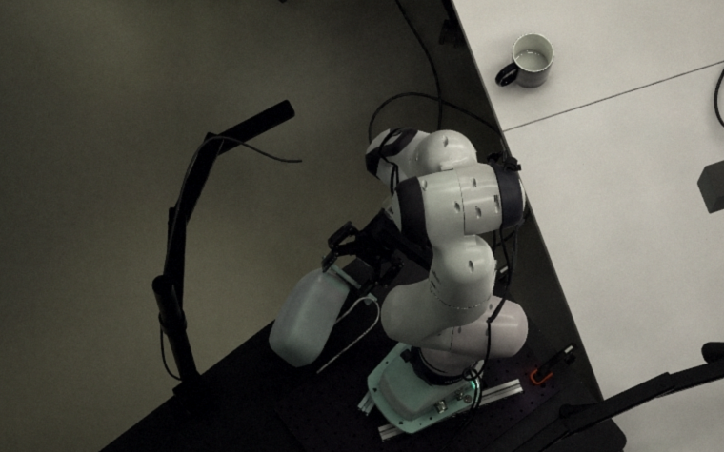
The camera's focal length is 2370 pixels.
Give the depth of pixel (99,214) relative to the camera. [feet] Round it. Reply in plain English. Around 18 ft.
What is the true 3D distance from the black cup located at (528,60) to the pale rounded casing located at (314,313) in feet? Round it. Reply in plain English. Somewhere around 2 ft.
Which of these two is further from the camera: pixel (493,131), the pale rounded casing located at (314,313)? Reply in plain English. Probably pixel (493,131).
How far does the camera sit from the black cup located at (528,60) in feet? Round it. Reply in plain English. 15 ft from the camera.
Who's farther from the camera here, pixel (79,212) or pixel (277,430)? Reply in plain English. It's pixel (79,212).
